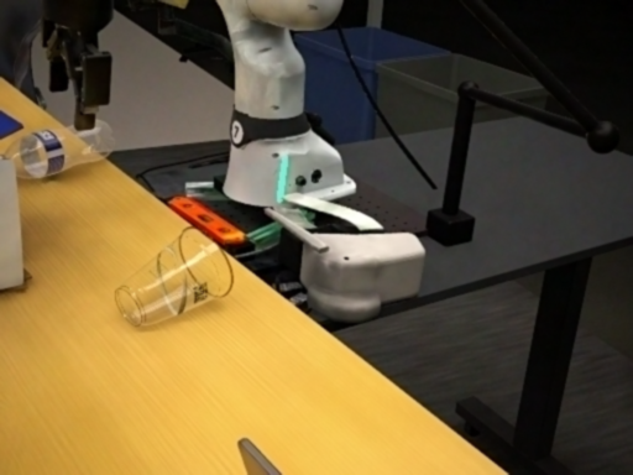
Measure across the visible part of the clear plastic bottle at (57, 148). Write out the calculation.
True size ≈ 6.3 cm
Endpoints: (52, 128), (64, 170)
Apparent size = √((64 − 52)² + (170 − 128)²) = 44 px
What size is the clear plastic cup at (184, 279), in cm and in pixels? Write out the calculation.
True size ≈ 12.5 cm
Endpoints: (132, 324), (221, 248)
Apparent size = √((221 − 132)² + (324 − 248)²) = 117 px
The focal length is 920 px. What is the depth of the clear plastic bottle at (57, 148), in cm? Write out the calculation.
Distance = focal length × true size ÷ apparent size = 920 × 6.3 ÷ 44 = 131.7 cm
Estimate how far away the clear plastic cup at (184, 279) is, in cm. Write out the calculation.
Distance = focal length × true size ÷ apparent size = 920 × 12.5 ÷ 117 = 98.3 cm
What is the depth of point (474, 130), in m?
2.147
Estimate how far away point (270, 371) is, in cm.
93.5
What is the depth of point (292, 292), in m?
1.347
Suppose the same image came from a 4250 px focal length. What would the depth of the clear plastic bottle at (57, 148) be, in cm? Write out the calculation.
Distance = focal length × true size ÷ apparent size = 4250 × 6.3 ÷ 44 = 608.5 cm
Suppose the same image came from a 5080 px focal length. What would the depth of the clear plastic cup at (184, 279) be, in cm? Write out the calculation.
Distance = focal length × true size ÷ apparent size = 5080 × 12.5 ÷ 117 = 542.7 cm
